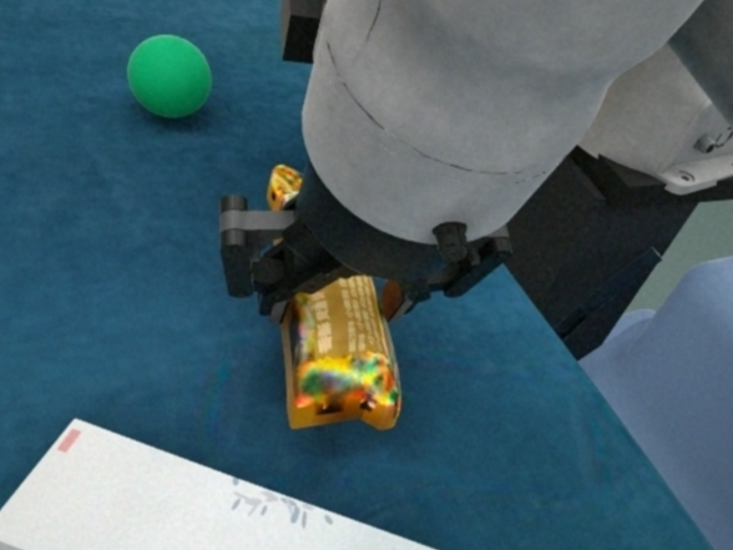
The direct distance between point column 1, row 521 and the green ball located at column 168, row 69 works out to 345 millimeters.
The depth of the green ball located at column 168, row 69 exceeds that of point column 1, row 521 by 233 millimeters.
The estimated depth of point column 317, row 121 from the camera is 209 millimeters.
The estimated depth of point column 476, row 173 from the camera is 183 millimeters.
